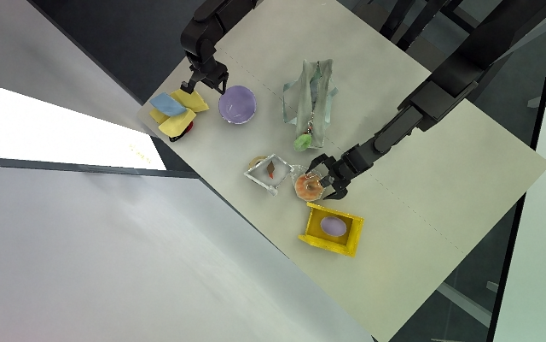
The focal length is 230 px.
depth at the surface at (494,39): 52.8cm.
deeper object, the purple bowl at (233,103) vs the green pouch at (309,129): The purple bowl.
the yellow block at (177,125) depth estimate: 77.6cm.
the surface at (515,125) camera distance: 148.1cm.
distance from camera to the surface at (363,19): 135.7cm.
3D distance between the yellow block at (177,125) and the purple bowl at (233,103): 20.8cm.
